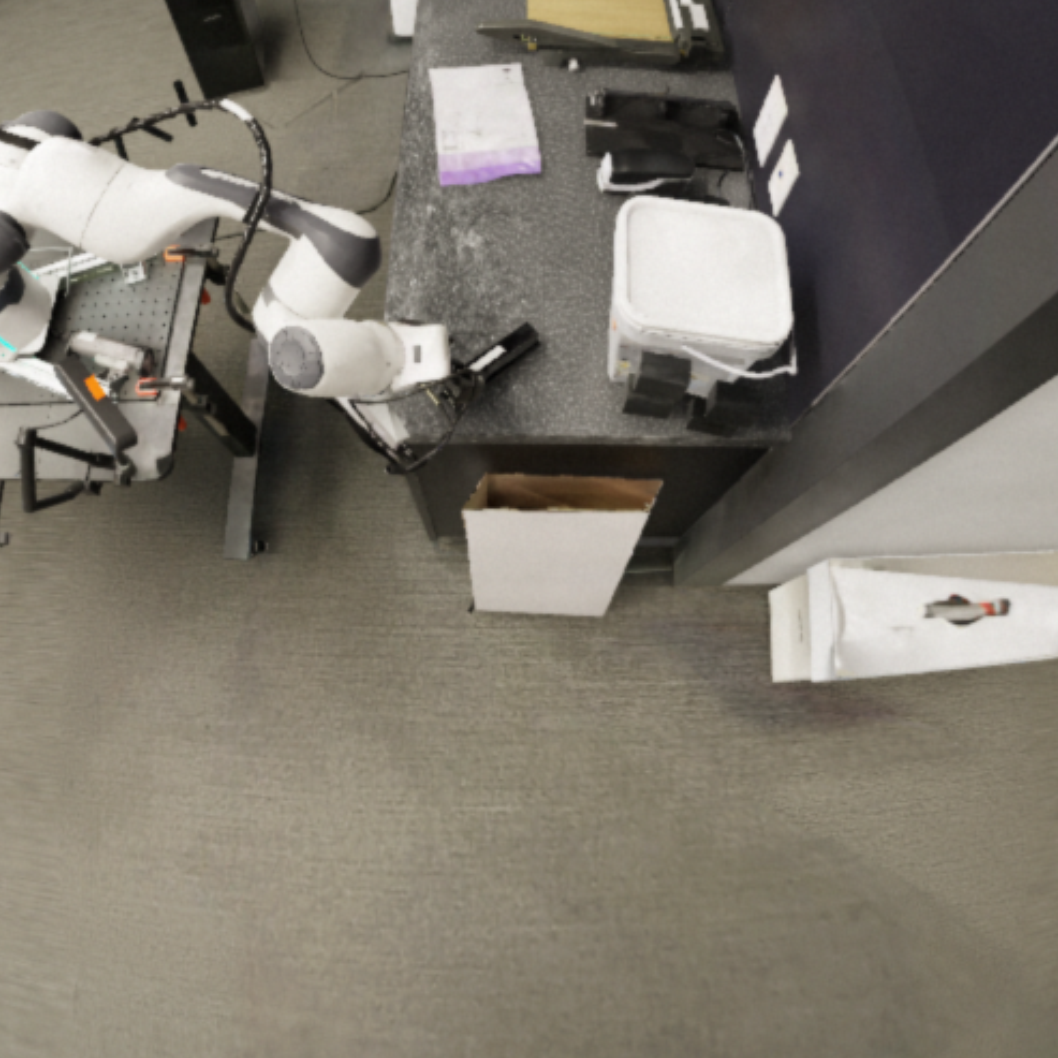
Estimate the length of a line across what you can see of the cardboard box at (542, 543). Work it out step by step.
True size ≈ 30.7 cm
Endpoints: (468, 540), (632, 547)
Apparent size = √((632 − 468)² + (547 − 540)²) = 164 px
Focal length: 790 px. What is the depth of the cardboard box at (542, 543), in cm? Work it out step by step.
Distance from the camera = focal length × true size / apparent size = 790 × 30.7 / 164 = 147.9 cm
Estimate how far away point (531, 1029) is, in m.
1.674
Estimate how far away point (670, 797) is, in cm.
183.2
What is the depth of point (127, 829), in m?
1.757
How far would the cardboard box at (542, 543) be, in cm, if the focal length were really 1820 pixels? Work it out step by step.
Distance from the camera = focal length × true size / apparent size = 1820 × 30.7 / 164 = 340.7 cm
